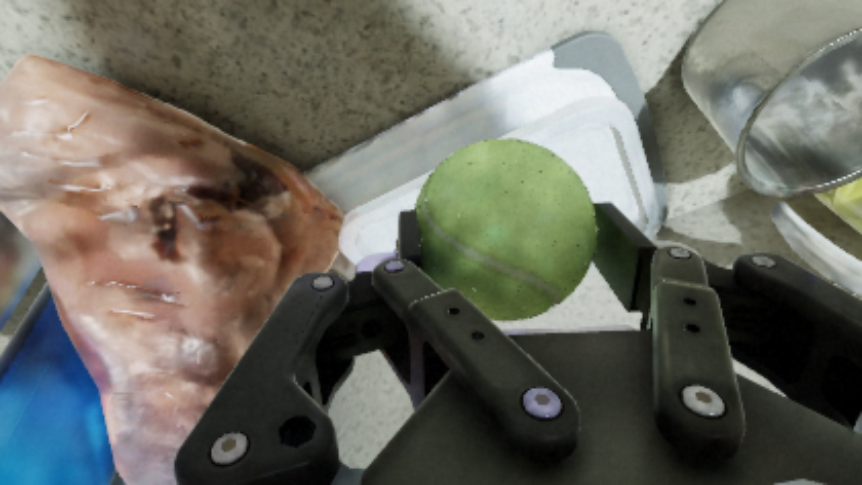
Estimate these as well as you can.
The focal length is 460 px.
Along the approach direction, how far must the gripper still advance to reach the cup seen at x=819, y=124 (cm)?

11.1 cm

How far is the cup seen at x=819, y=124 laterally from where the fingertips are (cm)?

21.3 cm to the right

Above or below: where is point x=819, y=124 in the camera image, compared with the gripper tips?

above

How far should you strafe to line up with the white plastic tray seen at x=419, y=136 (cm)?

2.7 cm to the left

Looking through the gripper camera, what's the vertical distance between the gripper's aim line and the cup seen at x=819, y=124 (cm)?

1.0 cm up

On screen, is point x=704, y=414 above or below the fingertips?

below

